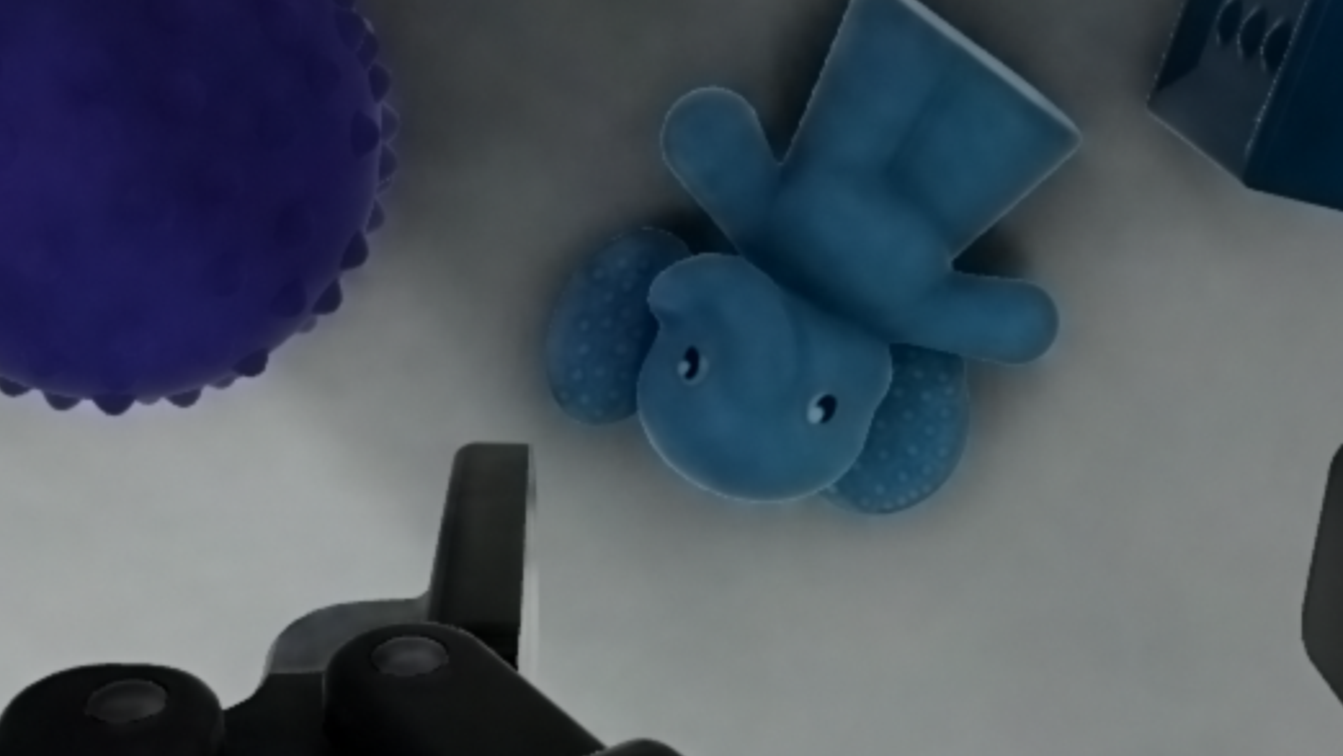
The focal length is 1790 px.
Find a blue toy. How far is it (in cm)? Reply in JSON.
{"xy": [849, 223], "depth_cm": 29.0}
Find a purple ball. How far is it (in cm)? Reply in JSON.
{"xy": [119, 29], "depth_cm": 23.1}
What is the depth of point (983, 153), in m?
0.286
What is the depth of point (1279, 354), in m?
0.328
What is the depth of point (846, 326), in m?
0.301
